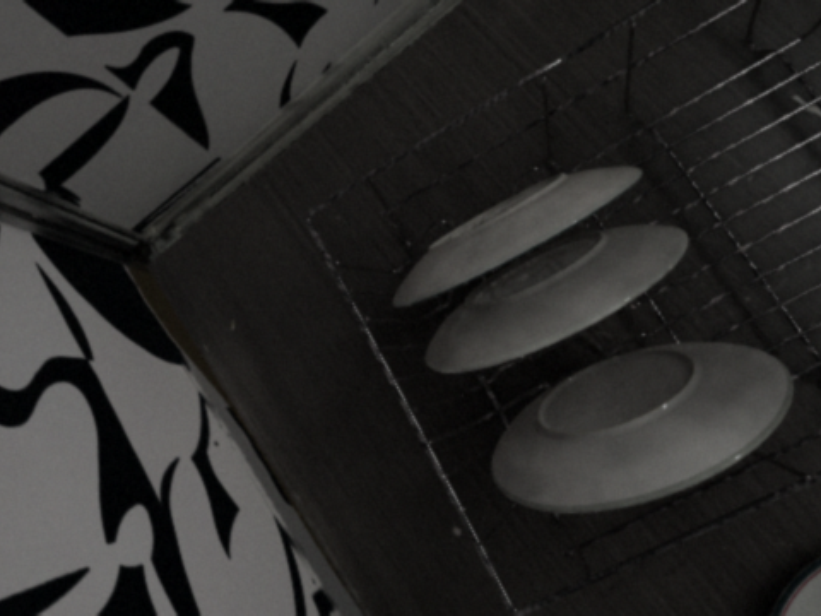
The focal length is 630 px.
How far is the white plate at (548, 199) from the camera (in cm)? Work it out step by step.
True size ≈ 17.8 cm
Opposite edges: (396, 291), (628, 166)
Size in pixels = √((628 − 396)² + (291 − 166)²) = 264 px
Distance from the camera = focal length × true size / size in pixels = 630 × 17.8 / 264 = 42.5 cm
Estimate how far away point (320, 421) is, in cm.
59.3
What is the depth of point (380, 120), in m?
0.621
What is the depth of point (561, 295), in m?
0.387
